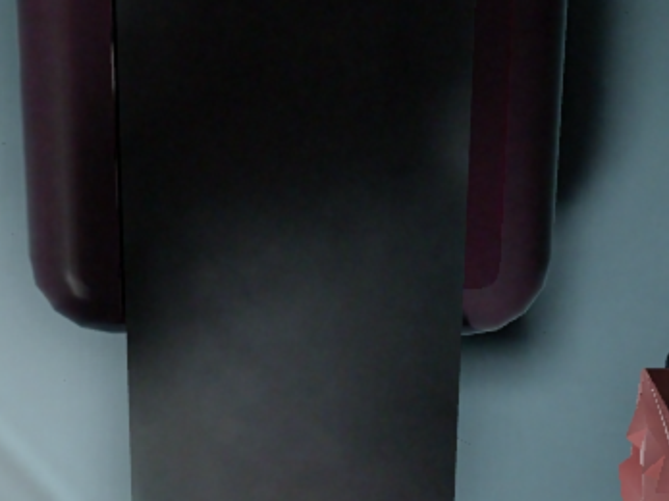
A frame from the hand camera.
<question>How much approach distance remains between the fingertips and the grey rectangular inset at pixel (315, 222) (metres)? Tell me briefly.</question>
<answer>Approx. 0.022 m.</answer>
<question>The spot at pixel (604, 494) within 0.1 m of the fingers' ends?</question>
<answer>yes</answer>
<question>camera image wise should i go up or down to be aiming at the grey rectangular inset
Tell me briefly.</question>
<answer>Up, as the camera sees it.</answer>
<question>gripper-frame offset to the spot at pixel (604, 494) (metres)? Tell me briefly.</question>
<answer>It's 0.034 m right, 0.022 m down and 0.036 m forward.</answer>
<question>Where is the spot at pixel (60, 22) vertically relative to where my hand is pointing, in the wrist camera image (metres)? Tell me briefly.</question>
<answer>It's 0.029 m up.</answer>
